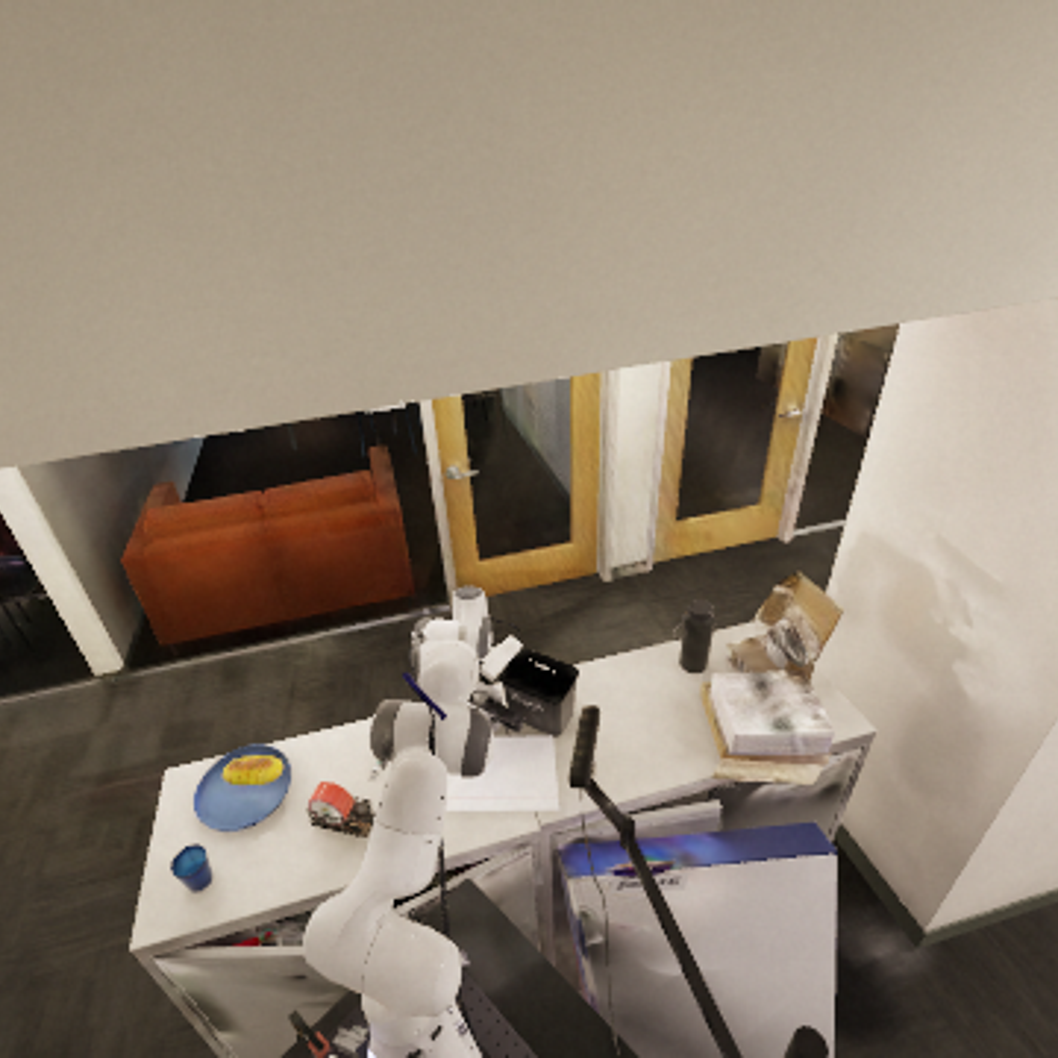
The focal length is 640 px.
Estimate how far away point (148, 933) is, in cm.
137.7
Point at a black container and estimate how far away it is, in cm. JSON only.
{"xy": [536, 680], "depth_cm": 167.8}
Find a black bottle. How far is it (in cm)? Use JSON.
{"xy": [703, 633], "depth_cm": 177.1}
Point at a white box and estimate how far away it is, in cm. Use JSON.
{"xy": [742, 709], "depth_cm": 159.2}
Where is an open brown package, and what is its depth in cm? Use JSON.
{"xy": [794, 603], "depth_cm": 179.6}
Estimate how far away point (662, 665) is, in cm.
190.2
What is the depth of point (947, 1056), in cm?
191.4
